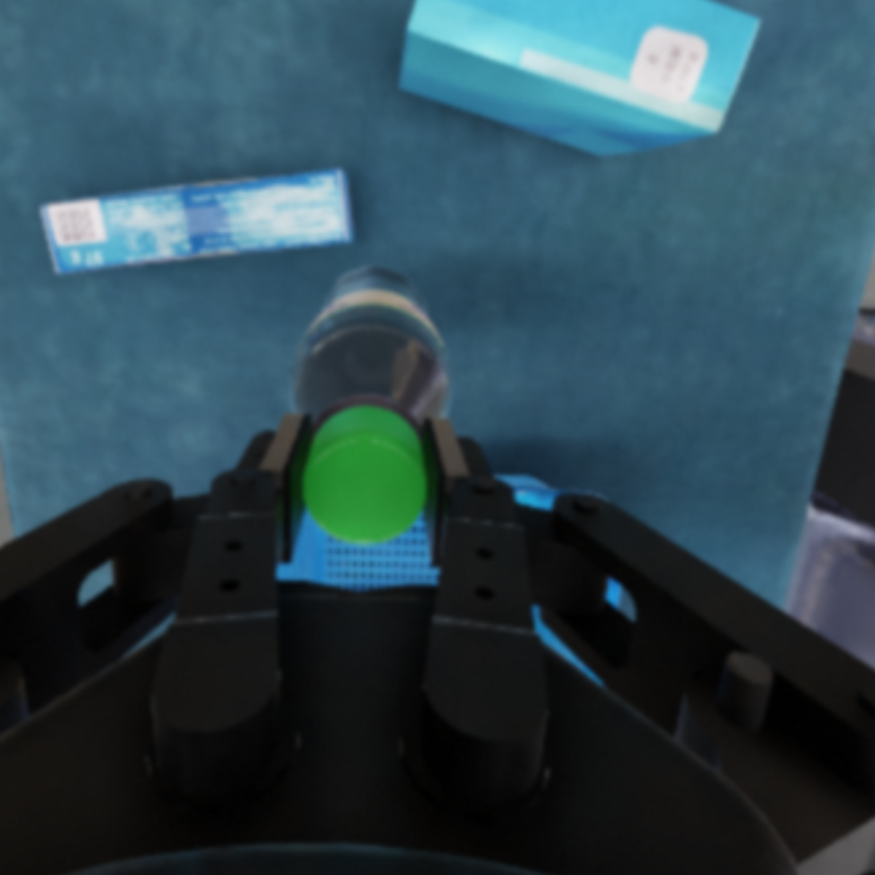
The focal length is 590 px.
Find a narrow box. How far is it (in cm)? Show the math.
Position in the image: (322, 209)
Endpoints: (48, 237), (350, 204)
Size in the image = sqrt((350 - 48)**2 + (237 - 204)**2) = 304 px
Actual size ~ 21.6 cm
Distance from the camera = focal length * actual size / size in the image = 590 * 21.6 / 304 = 41.9 cm
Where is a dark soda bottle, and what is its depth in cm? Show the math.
Position in the image: (365, 330)
Endpoints: (297, 348), (448, 356)
Size in the image = sqrt((448 - 297)**2 + (356 - 348)**2) = 151 px
Actual size ~ 5.4 cm
Distance from the camera = focal length * actual size / size in the image = 590 * 5.4 / 151 = 21.1 cm
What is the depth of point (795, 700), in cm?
6.9
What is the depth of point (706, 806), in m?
0.056
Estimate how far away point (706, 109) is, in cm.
28.4
